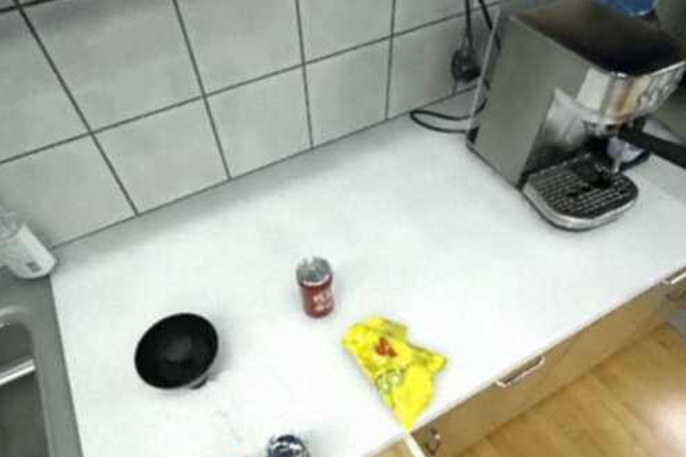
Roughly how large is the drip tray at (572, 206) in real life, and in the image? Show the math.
Physical span: about 18.9 cm
Opposite edges: (536, 212), (628, 177)
Apparent span = sqrt((628 - 536)^2 + (212 - 177)^2) = 98 px
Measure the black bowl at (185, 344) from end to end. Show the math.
Physical span: about 12.5 cm
Opposite edges: (135, 351), (217, 351)
Apparent span = 217 - 135 = 82 px
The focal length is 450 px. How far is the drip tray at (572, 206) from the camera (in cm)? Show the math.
Distance = focal length * physical span / apparent span = 450 * 18.9 / 98 = 86.8 cm
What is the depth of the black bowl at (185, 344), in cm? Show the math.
Distance = focal length * physical span / apparent span = 450 * 12.5 / 82 = 68.6 cm
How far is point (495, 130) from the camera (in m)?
0.888
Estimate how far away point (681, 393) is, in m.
1.505
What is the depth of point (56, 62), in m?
0.663
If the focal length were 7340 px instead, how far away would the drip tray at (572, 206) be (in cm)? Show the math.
Distance = focal length * physical span / apparent span = 7340 * 18.9 / 98 = 1415.6 cm
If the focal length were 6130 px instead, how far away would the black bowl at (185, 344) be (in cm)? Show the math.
Distance = focal length * physical span / apparent span = 6130 * 12.5 / 82 = 934.5 cm
